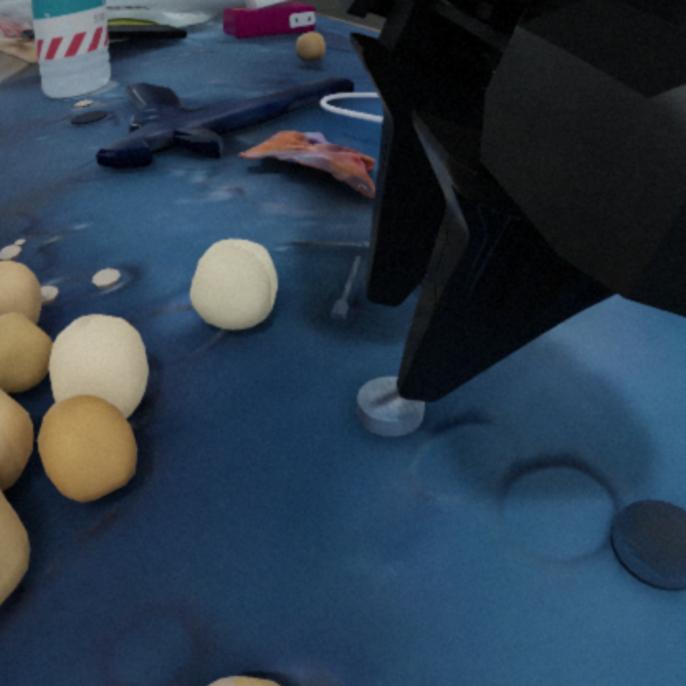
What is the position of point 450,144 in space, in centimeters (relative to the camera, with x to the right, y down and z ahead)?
(1.6, -3.2, 10.0)

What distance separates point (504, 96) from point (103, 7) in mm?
531

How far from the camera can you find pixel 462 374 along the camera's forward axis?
15.4 cm

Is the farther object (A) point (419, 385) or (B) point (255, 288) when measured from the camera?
(B) point (255, 288)

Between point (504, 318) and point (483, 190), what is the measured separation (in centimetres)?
4.9

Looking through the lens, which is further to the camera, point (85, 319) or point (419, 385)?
point (85, 319)

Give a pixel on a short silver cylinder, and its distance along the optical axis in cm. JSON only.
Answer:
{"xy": [377, 415], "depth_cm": 18.5}

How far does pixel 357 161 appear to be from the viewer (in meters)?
0.329

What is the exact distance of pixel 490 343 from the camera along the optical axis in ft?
0.472

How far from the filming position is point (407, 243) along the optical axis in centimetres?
18.5

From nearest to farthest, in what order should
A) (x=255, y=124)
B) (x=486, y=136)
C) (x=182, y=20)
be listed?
1. (x=486, y=136)
2. (x=255, y=124)
3. (x=182, y=20)

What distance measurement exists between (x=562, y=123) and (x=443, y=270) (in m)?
0.064

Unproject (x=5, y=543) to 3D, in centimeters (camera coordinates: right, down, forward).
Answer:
(-8.3, 4.5, 13.9)

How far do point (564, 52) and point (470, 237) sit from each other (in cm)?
5.0

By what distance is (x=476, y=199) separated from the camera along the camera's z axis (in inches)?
3.74

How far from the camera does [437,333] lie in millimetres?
140

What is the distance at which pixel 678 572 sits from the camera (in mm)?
143

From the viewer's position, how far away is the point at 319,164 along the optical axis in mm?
312
